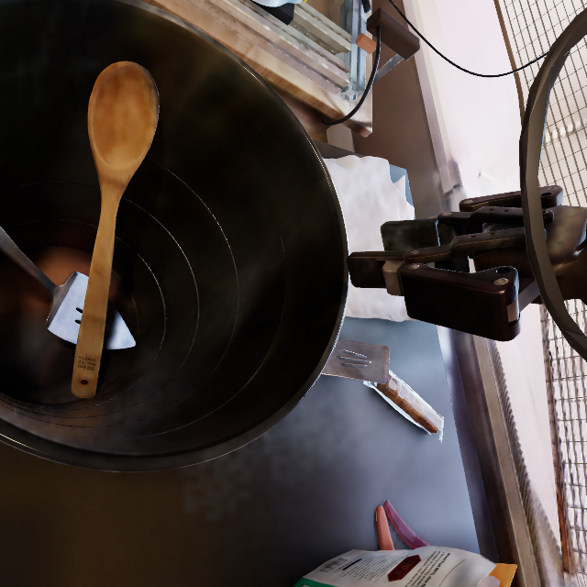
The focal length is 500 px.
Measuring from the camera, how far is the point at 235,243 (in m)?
0.434

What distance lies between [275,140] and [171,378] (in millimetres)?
214

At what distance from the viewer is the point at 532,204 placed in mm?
105

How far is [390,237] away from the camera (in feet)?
1.099

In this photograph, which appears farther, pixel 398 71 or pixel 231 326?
pixel 398 71

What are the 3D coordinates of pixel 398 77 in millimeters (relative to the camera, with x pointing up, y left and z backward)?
(744, -362, -1727)

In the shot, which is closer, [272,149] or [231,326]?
[272,149]

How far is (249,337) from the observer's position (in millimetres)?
394

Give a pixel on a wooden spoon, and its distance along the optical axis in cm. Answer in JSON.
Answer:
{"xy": [126, 104], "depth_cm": 35.7}

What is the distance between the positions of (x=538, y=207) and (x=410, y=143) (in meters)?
1.662

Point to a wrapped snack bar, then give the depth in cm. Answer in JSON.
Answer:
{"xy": [398, 390], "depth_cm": 70.9}

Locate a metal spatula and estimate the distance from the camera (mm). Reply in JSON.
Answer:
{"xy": [377, 372], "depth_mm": 662}

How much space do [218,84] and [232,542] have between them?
44.6 centimetres

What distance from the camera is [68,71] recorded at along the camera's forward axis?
0.332 m

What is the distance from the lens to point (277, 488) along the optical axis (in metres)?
0.578

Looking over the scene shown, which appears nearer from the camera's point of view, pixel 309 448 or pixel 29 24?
pixel 29 24

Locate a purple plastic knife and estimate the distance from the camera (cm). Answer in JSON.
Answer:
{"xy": [411, 542], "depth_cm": 66.7}

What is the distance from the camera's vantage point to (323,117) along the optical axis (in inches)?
34.49

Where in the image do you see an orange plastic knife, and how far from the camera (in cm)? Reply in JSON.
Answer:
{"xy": [384, 538], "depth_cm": 64.3}

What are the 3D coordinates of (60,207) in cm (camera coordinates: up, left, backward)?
(7.8, 21.3, -45.8)

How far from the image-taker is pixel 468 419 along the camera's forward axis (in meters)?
1.310
